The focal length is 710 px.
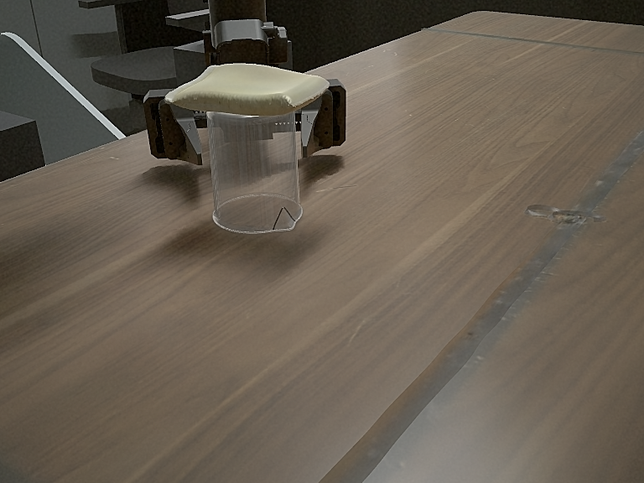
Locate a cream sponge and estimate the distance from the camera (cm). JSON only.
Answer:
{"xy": [225, 80], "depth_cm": 54.7}

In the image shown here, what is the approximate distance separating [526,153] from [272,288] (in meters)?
0.34

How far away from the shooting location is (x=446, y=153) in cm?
70.5

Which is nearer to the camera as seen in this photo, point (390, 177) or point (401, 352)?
point (401, 352)

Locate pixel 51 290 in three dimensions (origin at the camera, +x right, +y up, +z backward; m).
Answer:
(-0.187, -0.034, -0.489)

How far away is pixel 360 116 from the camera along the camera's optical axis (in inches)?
32.23

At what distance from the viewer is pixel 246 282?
1.617 ft

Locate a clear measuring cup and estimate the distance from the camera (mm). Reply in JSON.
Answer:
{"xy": [271, 179], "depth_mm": 543}

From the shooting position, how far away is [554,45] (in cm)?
111.6

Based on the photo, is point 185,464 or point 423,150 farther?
point 423,150

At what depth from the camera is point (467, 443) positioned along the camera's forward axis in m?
0.35

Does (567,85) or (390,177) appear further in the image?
(567,85)

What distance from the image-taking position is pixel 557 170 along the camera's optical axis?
66.0cm

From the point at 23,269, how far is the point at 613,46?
94.9 cm

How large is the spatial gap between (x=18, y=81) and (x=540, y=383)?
105.2cm

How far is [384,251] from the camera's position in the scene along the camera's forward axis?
0.53 meters

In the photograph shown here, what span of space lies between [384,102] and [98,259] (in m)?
0.45

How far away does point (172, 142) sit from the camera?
654mm

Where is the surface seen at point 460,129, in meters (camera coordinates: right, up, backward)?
(0.151, 0.122, -0.769)
